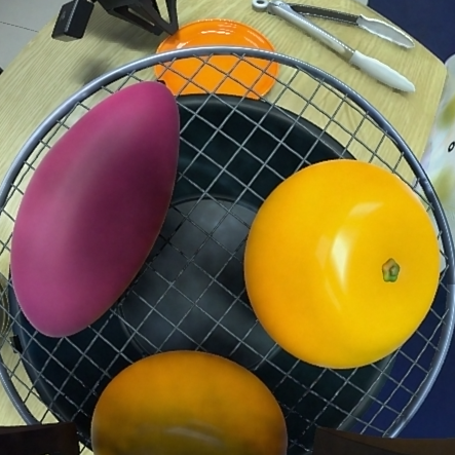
### Does the TCP fall short of the spot at pixel [271, 114] after 70 millimeters along its heading? Write 1 for yes and 0 for no.
0

### In the hand cam, gripper up or down to aim squarely at the spot at pixel [156, 229]?
up

### The spot at pixel [151, 10], left or right of the fingertips, and how much?
left: 60 millimeters

### left shift needed to align gripper with the spot at pixel [156, 229]? Write 1 for yes and 0 for no.
1

### How far forward along the tool axis does the spot at pixel [151, 10] sit relative to the gripper's fingertips?
129 millimeters

### How far must I translate sideways so my jaws align with the spot at pixel [271, 114]?
right: 38 millimeters

### how far ahead of the gripper tips is the spot at pixel [156, 229] along its axis
13 millimeters

